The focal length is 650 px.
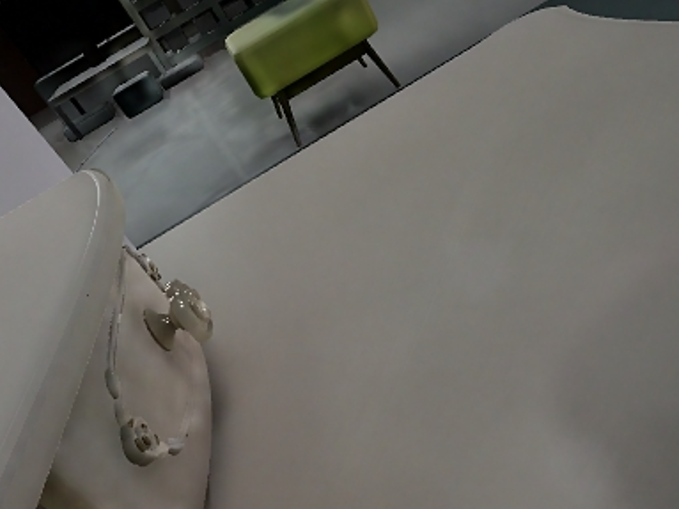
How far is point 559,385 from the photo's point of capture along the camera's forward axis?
0.189 meters

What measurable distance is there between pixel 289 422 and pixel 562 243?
12.1cm

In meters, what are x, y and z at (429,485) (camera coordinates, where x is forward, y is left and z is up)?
(0.185, -0.026, -0.066)

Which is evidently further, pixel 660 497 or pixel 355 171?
pixel 355 171

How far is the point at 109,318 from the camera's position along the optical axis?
22.4 centimetres

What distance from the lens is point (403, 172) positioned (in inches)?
13.83

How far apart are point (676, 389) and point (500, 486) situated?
5.4 centimetres

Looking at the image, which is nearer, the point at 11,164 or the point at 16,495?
the point at 16,495

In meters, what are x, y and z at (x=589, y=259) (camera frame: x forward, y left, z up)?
(0.224, -0.089, -0.002)

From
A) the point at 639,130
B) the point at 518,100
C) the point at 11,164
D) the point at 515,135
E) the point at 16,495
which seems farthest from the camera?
the point at 11,164

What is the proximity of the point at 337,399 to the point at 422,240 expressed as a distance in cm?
8.9

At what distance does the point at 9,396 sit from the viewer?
0.153 m

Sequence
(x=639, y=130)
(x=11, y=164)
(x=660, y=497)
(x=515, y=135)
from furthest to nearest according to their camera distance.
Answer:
(x=11, y=164), (x=515, y=135), (x=639, y=130), (x=660, y=497)

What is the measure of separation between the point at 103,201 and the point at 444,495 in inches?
6.48

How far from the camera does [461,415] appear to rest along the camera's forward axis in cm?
19.9

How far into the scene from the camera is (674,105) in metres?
0.273

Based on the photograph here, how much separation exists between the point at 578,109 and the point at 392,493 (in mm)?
213

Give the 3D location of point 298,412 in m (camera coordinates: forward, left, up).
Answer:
(0.239, 0.015, -0.058)

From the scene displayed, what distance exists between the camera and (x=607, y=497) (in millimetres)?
156

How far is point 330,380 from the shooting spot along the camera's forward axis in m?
0.244

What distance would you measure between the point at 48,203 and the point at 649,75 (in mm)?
285

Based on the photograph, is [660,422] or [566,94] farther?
[566,94]

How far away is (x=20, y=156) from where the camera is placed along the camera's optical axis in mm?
715
